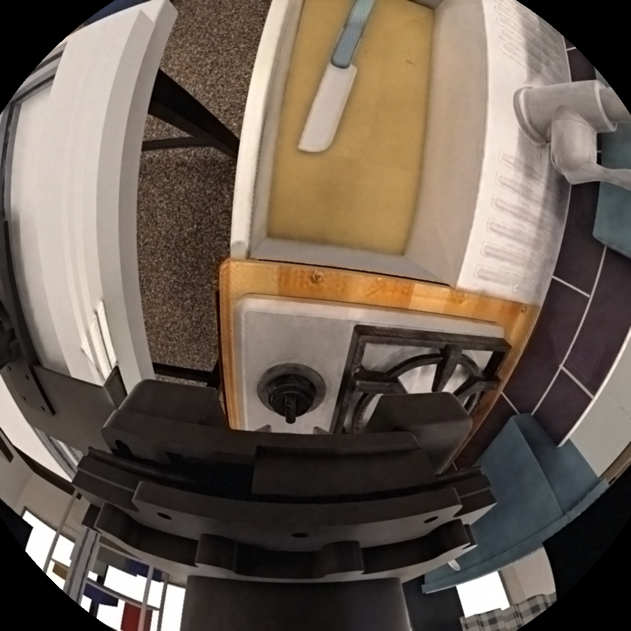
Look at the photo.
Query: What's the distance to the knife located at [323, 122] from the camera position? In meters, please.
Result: 0.190 m
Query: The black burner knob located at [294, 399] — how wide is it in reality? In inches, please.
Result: 1.3 in
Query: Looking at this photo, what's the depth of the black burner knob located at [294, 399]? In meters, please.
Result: 0.156 m
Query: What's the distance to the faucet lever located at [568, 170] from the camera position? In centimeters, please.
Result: 8.5 cm
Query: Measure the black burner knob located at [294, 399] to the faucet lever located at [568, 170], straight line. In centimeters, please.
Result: 23.4 cm
